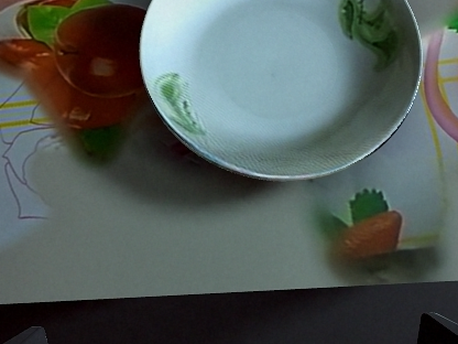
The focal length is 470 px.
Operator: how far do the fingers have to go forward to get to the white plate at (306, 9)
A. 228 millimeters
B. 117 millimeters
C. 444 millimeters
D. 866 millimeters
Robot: A
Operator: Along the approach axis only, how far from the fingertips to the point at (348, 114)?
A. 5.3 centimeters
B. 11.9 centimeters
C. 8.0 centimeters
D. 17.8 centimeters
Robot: D
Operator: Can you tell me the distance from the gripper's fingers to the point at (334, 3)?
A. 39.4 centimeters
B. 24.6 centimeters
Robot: B
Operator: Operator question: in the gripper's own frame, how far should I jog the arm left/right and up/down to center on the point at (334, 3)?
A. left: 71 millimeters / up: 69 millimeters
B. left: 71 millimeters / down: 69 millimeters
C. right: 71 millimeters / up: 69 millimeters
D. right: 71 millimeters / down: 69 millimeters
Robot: C
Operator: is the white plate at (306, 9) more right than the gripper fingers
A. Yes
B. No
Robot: A
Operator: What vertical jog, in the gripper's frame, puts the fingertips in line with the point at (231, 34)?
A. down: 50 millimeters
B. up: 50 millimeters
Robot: B
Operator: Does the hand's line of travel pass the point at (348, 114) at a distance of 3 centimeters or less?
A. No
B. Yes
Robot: A
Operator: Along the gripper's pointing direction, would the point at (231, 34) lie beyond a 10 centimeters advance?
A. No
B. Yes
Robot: B
